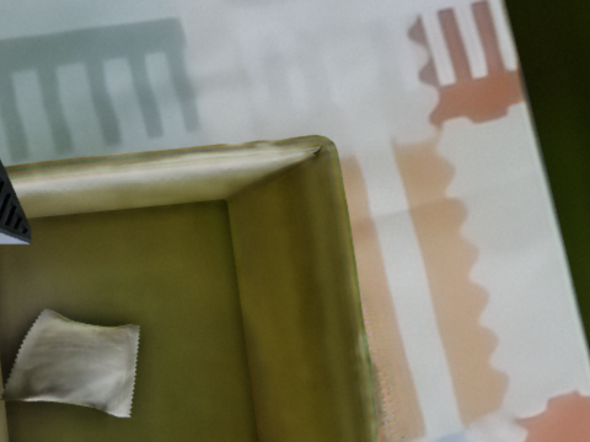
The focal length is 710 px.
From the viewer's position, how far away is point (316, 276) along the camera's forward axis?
0.932 ft

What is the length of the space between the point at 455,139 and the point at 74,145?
0.778 ft

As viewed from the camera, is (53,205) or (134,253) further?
(134,253)

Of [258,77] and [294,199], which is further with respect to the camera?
[258,77]

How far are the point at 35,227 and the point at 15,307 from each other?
1.68 inches

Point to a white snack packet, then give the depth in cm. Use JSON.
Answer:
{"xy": [57, 341], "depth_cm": 34.7}

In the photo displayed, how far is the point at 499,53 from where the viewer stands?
47.7cm

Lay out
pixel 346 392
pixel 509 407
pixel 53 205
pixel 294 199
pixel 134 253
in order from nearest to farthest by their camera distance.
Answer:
pixel 346 392
pixel 294 199
pixel 53 205
pixel 134 253
pixel 509 407

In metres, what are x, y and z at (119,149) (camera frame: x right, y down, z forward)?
(-0.098, -0.040, 0.391)

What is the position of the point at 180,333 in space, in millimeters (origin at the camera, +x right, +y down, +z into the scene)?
(-63, 62, 387)

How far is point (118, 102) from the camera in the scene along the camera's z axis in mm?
394

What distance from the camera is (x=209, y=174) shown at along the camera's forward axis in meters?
0.296

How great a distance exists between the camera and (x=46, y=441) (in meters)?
0.360

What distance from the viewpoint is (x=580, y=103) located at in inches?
21.95

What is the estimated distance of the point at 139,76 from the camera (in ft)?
1.308

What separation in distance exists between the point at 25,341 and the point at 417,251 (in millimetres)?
235

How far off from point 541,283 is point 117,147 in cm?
28.4

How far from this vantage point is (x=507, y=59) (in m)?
0.479
